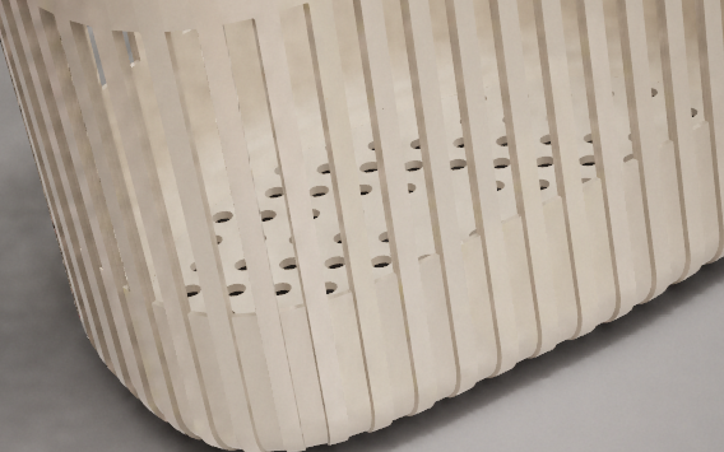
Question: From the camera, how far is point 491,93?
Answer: approximately 20.4 inches

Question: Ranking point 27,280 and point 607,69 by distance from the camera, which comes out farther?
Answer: point 27,280

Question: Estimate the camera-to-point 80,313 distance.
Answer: approximately 17.6 inches

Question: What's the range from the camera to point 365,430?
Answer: approximately 16.7 inches

